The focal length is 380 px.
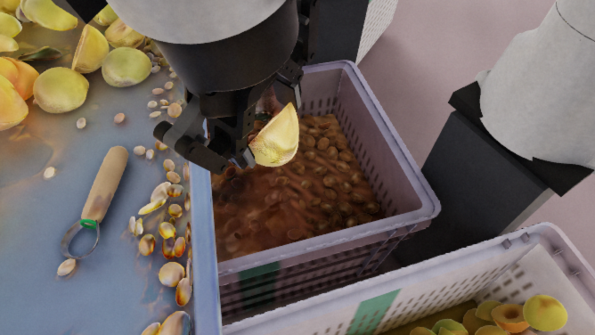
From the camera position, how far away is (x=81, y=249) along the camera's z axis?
353 mm

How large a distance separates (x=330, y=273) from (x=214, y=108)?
52.8cm

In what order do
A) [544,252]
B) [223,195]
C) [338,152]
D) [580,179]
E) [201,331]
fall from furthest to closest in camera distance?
[338,152], [223,195], [544,252], [580,179], [201,331]

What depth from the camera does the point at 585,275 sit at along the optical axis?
49.3cm

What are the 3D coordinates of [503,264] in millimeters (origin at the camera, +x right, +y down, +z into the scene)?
(304, 142, 565)

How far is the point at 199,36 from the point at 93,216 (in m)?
0.274

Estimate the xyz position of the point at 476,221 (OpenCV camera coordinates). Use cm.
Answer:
(25.0, 7.5, 53.6)

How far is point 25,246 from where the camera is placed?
352mm

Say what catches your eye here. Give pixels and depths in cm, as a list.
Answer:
- plastic crate (371, 151): 67.7 cm

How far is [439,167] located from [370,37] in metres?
0.651

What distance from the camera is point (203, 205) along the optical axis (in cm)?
32.9

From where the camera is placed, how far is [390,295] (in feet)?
1.600

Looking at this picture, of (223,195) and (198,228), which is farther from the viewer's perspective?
(223,195)

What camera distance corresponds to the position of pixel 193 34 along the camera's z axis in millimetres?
145

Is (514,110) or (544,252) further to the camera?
(544,252)

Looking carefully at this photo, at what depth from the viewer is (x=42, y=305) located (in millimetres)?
323

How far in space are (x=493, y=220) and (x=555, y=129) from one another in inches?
6.03

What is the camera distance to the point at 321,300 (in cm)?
45.5
